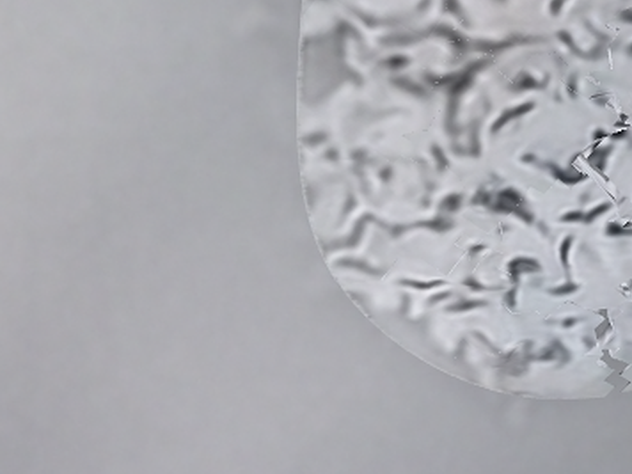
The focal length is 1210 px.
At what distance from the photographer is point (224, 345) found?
160mm

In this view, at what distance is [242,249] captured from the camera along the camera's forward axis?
153 mm

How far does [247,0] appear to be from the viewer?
0.451ft

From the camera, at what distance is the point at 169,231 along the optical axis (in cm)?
15.1

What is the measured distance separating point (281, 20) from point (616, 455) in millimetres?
78

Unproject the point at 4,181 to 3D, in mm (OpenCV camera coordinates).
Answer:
(-38, -7, 148)

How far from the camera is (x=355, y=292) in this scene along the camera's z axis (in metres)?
0.155

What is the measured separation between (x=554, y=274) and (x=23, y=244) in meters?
0.066

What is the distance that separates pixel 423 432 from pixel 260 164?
46 millimetres

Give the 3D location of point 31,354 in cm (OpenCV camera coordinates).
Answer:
(-3.8, 1.6, 16.0)

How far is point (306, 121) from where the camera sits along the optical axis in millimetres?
143

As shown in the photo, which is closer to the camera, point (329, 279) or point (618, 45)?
point (618, 45)

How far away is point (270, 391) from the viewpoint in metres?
0.163

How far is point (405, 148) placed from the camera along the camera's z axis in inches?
5.57

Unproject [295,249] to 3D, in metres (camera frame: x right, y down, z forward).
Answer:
(-0.003, 0.002, 0.153)

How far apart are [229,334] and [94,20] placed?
4.5cm

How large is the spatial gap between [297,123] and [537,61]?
0.029 metres

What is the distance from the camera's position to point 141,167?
0.482ft
